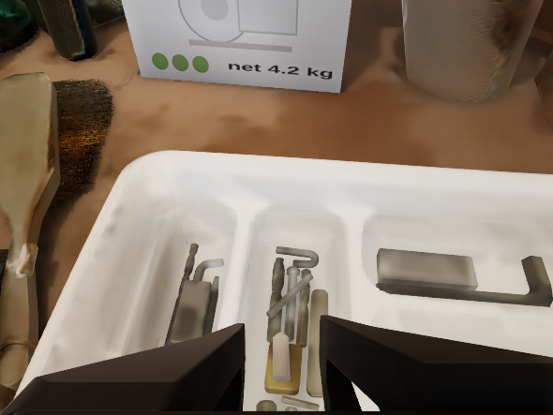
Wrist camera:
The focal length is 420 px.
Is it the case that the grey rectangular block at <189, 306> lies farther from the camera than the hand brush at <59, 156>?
No.
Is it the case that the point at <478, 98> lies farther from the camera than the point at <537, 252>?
Yes.
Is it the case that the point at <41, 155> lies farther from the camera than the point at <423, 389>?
Yes.
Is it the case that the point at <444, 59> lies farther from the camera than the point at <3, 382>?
Yes.
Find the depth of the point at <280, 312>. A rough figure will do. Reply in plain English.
It's roughly 25 cm from the lens.
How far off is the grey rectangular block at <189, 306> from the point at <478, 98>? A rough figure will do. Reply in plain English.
I get 34 cm.
